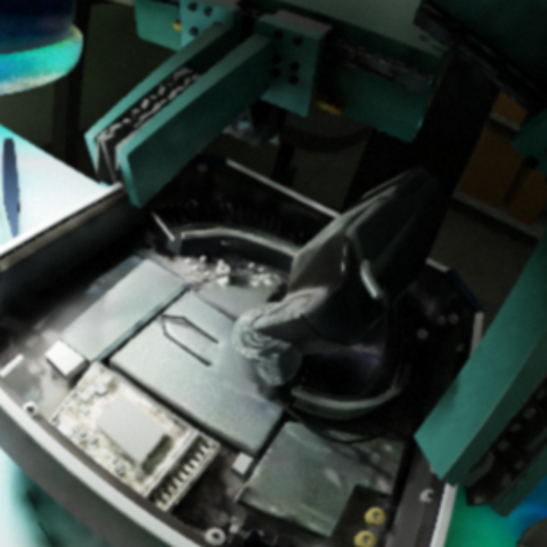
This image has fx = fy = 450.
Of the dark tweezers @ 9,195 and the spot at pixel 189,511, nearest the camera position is the spot at pixel 189,511.
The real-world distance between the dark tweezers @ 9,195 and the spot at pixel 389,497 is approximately 21.5 centimetres.
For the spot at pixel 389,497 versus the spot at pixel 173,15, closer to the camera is the spot at pixel 389,497.
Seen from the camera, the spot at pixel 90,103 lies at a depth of 178.3 centimetres.
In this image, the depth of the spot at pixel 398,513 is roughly 9.7 centimetres.
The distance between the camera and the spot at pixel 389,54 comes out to 14.7 centimetres.
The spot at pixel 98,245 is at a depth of 13.7 centimetres.
